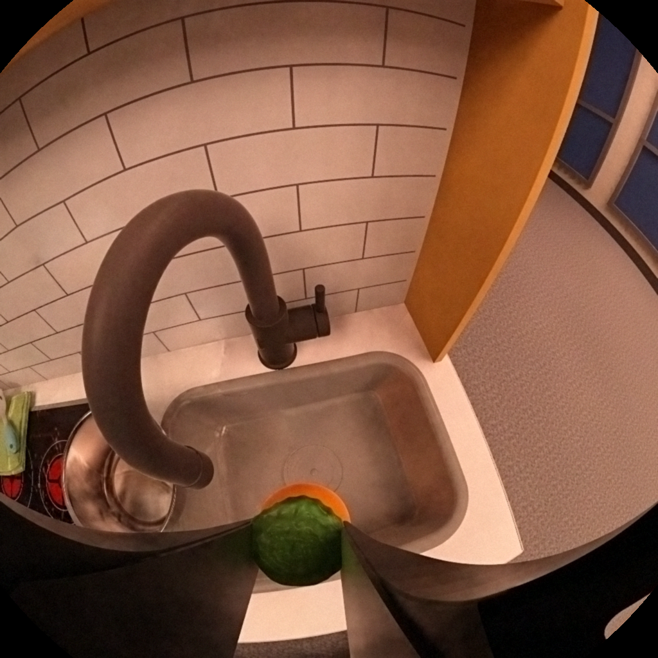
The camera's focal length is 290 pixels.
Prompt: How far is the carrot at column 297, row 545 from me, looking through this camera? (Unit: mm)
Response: 67 mm.

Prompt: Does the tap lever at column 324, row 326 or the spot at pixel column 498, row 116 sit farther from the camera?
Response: The tap lever at column 324, row 326.

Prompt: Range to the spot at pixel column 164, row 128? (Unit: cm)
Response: 10.7 cm.

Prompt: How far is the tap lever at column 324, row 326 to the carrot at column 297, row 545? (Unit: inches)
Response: 6.8 in.

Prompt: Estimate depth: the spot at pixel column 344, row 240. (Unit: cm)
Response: 21.0 cm.

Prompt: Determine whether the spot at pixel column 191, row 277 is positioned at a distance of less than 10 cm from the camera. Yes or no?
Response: No.

